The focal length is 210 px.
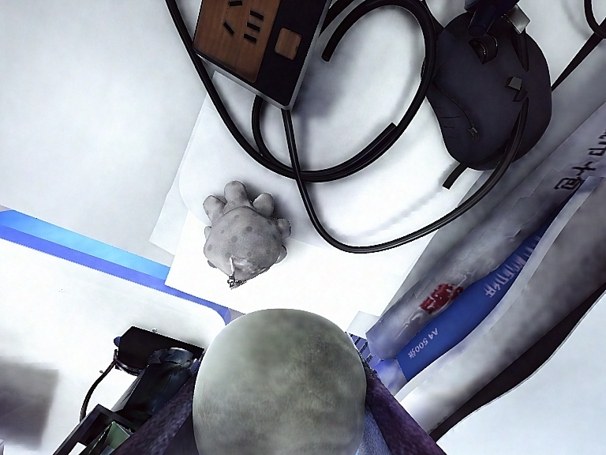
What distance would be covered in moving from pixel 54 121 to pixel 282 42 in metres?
0.209

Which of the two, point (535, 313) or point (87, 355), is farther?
point (87, 355)

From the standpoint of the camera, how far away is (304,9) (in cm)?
12.8

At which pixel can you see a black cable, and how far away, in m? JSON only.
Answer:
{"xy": [346, 24], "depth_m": 0.152}

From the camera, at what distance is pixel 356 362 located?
0.066 meters

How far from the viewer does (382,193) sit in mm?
198

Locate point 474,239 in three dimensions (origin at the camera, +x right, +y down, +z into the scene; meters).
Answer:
(0.166, 0.012, 0.202)

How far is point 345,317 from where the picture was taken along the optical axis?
245 millimetres

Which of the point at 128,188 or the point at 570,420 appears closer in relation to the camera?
the point at 570,420

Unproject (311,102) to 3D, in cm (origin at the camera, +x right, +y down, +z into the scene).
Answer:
(0.7, -10.4, 17.4)

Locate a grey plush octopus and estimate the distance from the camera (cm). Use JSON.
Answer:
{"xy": [238, 230], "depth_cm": 15.3}

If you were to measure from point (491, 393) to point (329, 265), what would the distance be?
16.4 centimetres

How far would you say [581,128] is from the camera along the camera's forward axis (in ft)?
0.585

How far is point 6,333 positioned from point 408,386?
1.510 ft

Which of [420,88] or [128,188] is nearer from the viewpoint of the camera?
[420,88]

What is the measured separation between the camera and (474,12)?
4.98 inches

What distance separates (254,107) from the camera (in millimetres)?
170

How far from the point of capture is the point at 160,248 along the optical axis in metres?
0.220

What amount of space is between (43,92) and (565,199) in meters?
0.434
